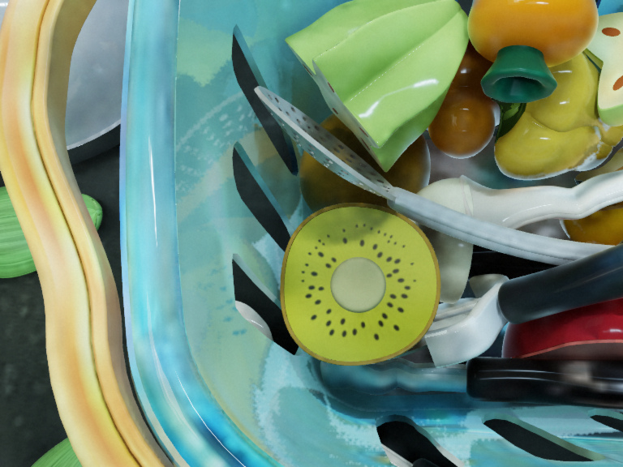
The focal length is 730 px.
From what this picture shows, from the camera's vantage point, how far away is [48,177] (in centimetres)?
13.0

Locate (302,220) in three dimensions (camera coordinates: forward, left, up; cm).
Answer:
(25.3, 0.3, 0.5)

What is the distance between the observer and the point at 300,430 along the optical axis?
6.19 inches

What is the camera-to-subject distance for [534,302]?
19.8cm

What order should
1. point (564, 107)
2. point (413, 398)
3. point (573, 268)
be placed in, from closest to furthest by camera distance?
1. point (573, 268)
2. point (564, 107)
3. point (413, 398)

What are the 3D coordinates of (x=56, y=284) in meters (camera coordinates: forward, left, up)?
(0.121, 0.042, -0.008)

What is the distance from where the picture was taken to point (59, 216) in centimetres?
12.6

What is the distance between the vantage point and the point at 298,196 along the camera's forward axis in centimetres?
25.2

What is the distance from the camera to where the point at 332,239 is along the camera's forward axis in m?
0.205

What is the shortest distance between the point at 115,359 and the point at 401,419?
0.127 metres

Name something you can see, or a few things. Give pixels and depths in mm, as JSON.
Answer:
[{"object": "green toy food", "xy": [422, 51], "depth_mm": 207}, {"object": "toy skimmer", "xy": [497, 238], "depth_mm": 204}]

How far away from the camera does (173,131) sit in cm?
13.1

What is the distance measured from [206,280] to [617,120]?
0.148 m

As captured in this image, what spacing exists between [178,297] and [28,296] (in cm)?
15.2

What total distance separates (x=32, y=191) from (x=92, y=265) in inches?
0.68

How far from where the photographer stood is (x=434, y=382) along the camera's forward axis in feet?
0.713

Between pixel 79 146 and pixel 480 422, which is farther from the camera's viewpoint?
pixel 79 146

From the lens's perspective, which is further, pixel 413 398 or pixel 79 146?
pixel 79 146
